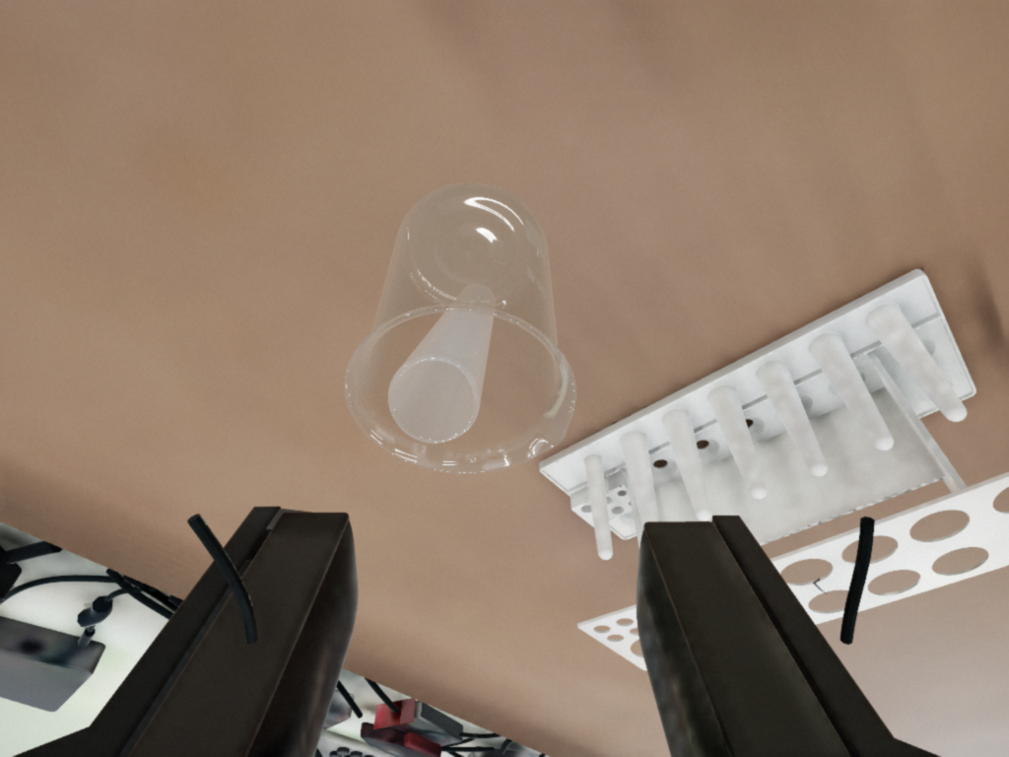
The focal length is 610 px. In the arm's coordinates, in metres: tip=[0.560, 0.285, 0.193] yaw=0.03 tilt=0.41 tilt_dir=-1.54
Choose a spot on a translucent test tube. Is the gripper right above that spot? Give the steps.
Translucent test tube: at (441, 386)
Going straight down, the gripper lands at: (501, 134)
Gap right in the picture ≈ -0.015 m
Gap up in the picture ≈ -0.017 m
Picture right, in the arm's axes = (cos(yaw), sin(yaw)) = (cos(0.03), sin(0.03)) = (1.000, 0.030)
Picture up, in the arm's axes = (-sin(yaw), cos(yaw)) = (-0.030, 1.000)
Move = gap right · picture right + gap up · picture up = -0.015 · (1.000, 0.030) + (-0.017) · (-0.030, 1.000) = (-0.014, -0.017) m
Goal = tip + move = (0.560, 0.285) + (-0.014, -0.017) = (0.546, 0.268) m
Distance to move = √((-0.014)² + (-0.017)²) = 0.022 m
Lined up (within 0.02 m)? 0.022 ≥ 0.02, so no
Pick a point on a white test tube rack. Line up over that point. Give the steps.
White test tube rack: at (823, 448)
Going straight down, the gripper lands at: (501, 134)
Gap right in the picture ≈ 0.175 m
Gap up in the picture ≈ -0.160 m
Picture right, in the arm's axes = (cos(yaw), sin(yaw)) = (cos(0.03), sin(0.03)) = (1.000, 0.030)
Picture up, in the arm's axes = (-sin(yaw), cos(yaw)) = (-0.030, 1.000)
Move = gap right · picture right + gap up · picture up = 0.175 · (1.000, 0.030) + (-0.160) · (-0.030, 1.000) = (0.180, -0.155) m
Goal = tip + move = (0.560, 0.285) + (0.180, -0.155) = (0.740, 0.130) m
Distance to move = √(0.180² + (-0.155)²) = 0.238 m
Lined up already (within 0.02 m)? 0.238 ≥ 0.02, so no
